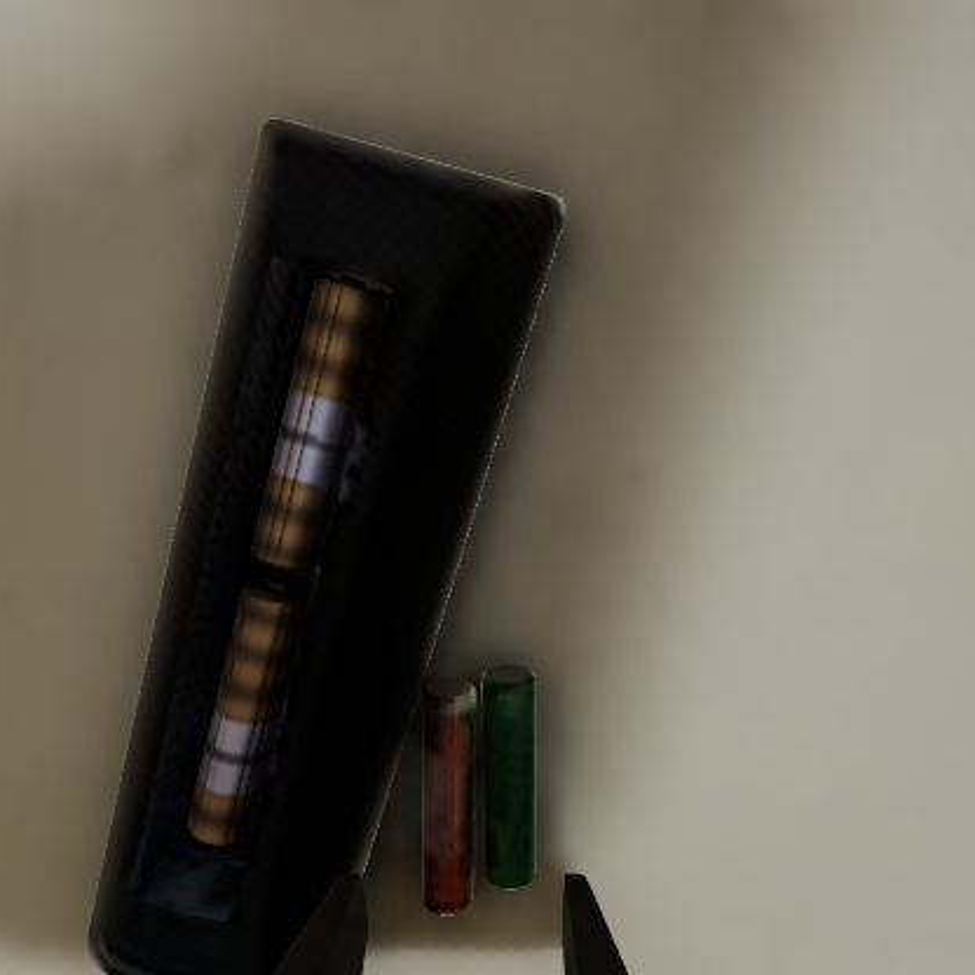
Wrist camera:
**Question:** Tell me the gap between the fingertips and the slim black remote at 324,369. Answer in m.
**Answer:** around 0.089 m

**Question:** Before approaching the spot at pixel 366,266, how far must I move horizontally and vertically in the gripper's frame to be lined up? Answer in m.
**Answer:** 0.014 m to the left, 0.095 m up

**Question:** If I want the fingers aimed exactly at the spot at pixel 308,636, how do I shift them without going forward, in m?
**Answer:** 0.026 m to the left, 0.038 m up

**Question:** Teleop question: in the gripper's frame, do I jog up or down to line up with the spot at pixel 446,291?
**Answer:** up

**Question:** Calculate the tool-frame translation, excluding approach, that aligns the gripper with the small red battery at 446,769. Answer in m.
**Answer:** 0.004 m to the left, 0.008 m up

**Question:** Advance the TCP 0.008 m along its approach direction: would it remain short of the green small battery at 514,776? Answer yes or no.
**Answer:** yes

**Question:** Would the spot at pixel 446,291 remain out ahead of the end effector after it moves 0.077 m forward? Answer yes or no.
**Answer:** no

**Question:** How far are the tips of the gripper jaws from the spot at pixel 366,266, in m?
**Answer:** around 0.103 m

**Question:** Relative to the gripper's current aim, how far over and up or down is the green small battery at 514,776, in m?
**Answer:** 0.008 m to the right, 0.006 m up

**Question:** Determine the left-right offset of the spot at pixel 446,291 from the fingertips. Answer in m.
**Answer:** 0.002 m to the left

